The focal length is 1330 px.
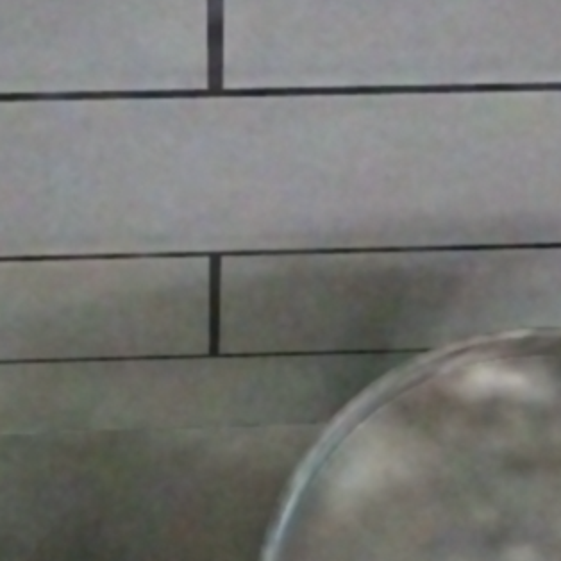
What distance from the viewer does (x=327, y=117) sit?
0.134m

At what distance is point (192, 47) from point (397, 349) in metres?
0.087

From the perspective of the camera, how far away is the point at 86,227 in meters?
0.154

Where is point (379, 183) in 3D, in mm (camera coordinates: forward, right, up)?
(148, 11, 11)

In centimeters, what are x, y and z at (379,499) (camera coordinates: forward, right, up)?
(14.4, 1.1, -2.4)

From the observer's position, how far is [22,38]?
11.8cm

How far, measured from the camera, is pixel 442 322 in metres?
0.189

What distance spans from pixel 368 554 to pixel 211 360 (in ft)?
0.206

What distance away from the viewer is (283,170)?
0.144 metres

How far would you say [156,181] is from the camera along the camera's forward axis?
0.145 meters

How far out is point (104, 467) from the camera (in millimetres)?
226

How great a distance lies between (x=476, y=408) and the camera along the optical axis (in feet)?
0.489

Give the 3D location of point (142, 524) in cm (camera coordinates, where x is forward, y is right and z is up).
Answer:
(22.3, -2.3, -4.1)

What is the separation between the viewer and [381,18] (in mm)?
119

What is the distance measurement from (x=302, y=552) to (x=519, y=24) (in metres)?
0.059

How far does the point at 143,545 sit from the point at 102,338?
4.9 centimetres

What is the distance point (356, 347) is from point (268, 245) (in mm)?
40
